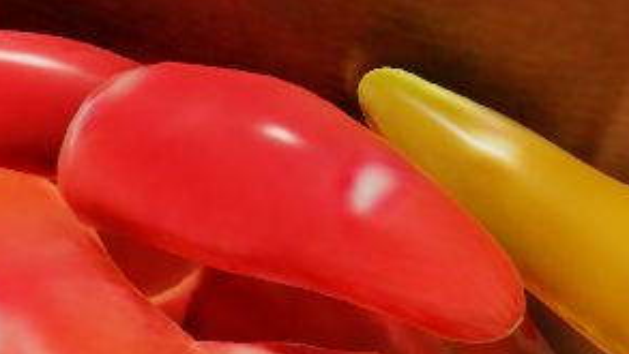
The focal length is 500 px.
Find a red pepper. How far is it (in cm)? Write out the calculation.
Pixel: (202, 144)
Opposite edges: (73, 120), (506, 253)
Span in pixels = sqrt((506 - 73)**2 + (253 - 120)**2) = 453 px
Actual span ~ 6.9 cm
Depth = focal length * actual span / span in pixels = 500 * 6.9 / 453 = 7.6 cm
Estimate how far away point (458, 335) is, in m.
0.068
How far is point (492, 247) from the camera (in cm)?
7.0
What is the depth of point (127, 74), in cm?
8.3
